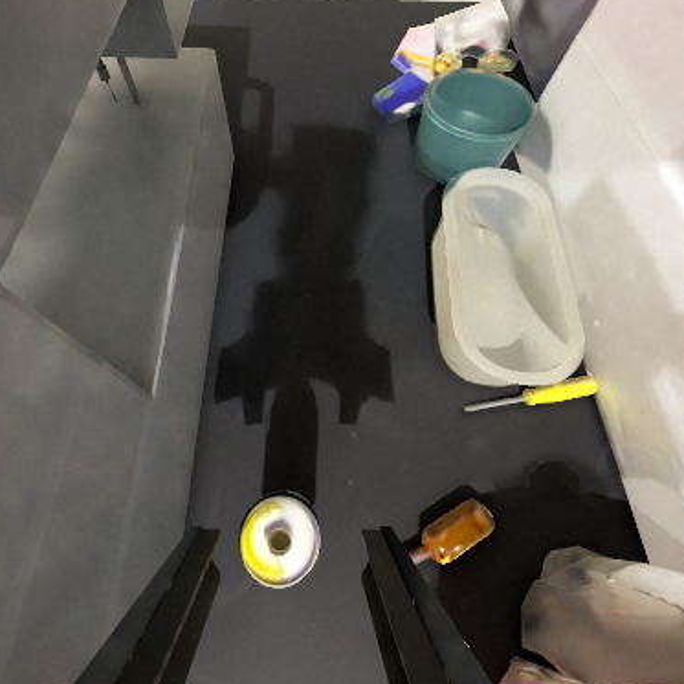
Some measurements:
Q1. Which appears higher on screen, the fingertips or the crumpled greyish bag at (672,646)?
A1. The fingertips are higher in the picture.

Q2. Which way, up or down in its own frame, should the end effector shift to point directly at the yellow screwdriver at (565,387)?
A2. It's up.

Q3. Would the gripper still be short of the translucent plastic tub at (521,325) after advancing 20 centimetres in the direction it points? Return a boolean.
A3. False

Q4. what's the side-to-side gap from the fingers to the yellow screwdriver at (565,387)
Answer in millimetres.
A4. For the yellow screwdriver at (565,387): 206 millimetres right.

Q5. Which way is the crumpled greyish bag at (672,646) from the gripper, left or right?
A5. Confirmed: right.

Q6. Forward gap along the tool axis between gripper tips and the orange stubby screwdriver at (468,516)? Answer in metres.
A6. Approximately 0.085 metres.

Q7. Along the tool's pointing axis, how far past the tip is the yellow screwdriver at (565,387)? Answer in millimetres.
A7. Still 127 millimetres.

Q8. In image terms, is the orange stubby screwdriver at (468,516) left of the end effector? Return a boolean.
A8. False

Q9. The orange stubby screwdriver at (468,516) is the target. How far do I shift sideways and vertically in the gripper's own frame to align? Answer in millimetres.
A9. It's 111 millimetres right and 27 millimetres down in the gripper's frame.

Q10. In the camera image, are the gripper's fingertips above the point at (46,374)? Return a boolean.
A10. False.

